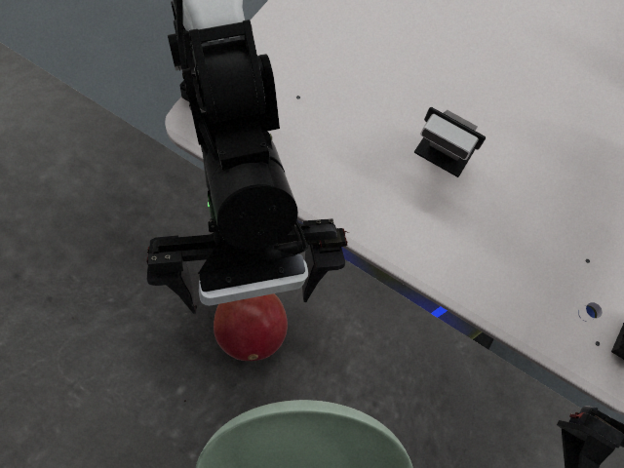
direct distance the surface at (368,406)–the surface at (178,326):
22.5 centimetres
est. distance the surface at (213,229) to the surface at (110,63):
136.0 centimetres
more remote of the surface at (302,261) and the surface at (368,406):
the surface at (368,406)
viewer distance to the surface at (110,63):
174.2 centimetres
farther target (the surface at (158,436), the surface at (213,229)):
the surface at (158,436)
